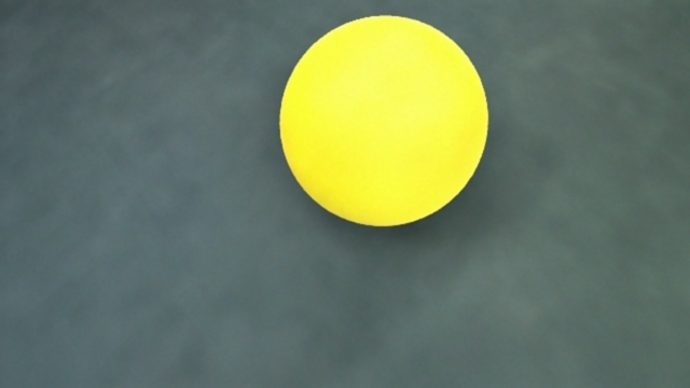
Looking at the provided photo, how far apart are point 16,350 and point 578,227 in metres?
0.16

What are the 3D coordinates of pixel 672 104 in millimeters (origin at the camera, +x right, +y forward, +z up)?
(101, 128, 28)

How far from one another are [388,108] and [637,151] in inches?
3.54

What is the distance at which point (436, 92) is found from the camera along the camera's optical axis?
0.261ft

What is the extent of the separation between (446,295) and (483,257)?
0.049 feet

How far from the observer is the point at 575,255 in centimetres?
11.1

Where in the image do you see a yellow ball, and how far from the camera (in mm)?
(392, 154), 80 mm

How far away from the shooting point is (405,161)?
81mm

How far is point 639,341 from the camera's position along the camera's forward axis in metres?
0.10

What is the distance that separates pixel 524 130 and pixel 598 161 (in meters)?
0.02

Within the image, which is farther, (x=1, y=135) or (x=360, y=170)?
(x=1, y=135)

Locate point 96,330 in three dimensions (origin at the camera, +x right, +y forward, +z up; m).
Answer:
(-0.068, 0.113, -0.038)

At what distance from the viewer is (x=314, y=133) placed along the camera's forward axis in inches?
3.30

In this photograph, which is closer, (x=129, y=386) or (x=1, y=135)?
(x=129, y=386)

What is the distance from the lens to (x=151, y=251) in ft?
0.40

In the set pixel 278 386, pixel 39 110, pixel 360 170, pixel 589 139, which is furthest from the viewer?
pixel 39 110

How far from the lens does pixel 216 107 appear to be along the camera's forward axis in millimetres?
142

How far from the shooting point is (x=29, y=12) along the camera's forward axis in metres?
0.17
